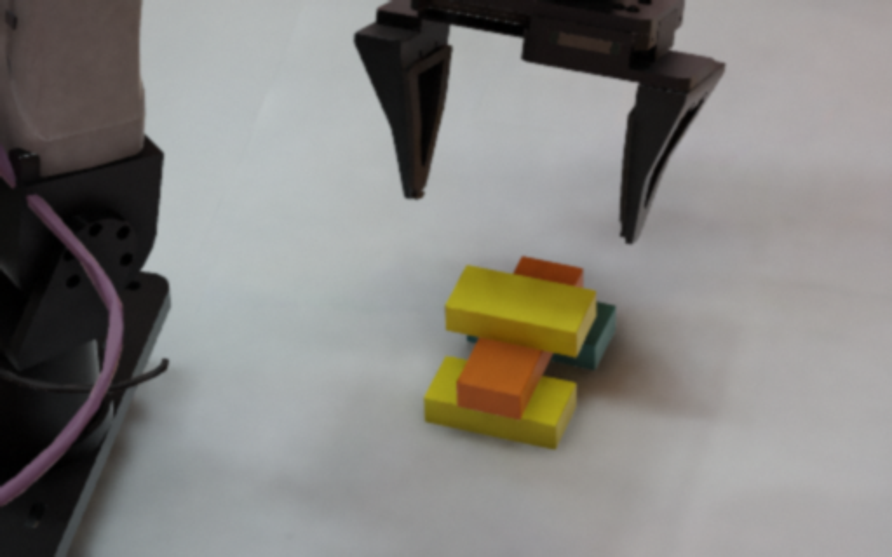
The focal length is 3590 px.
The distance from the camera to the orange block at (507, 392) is 1.51 m.
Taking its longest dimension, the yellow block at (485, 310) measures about 0.06 m.
